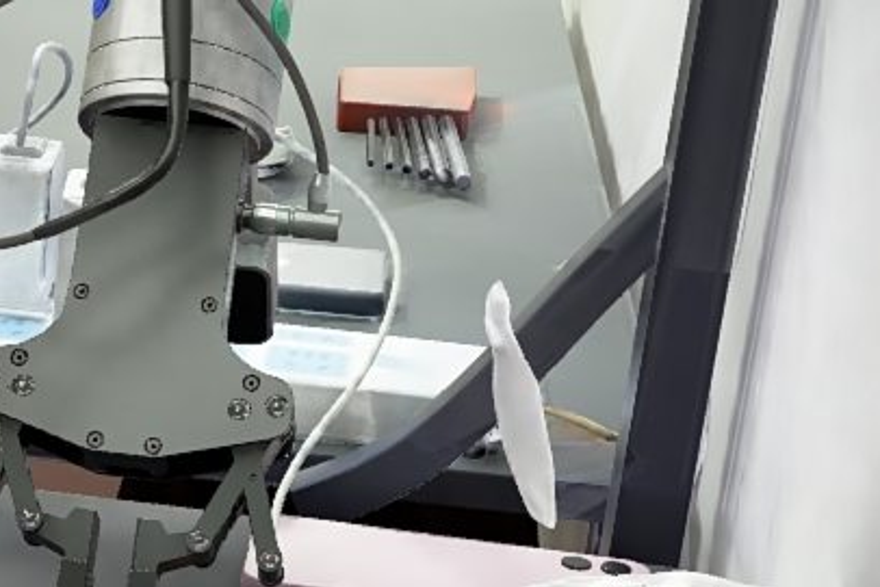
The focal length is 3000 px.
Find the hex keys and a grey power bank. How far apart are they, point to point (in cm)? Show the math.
Hex keys: pixel (367, 98), depth ≈ 175.6 cm
Grey power bank: pixel (350, 271), depth ≈ 143.8 cm
Offset across the image ≈ 13.2 cm
Depth offset = 175.6 - 143.8 = 31.8 cm
Total distance = sqrt(offset across the image^2 + depth offset^2) = sqrt(13.2^2 + 31.8^2) = 34.4 cm
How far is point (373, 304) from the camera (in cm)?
141.1
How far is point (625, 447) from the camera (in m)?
1.160
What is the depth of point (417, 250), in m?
1.535
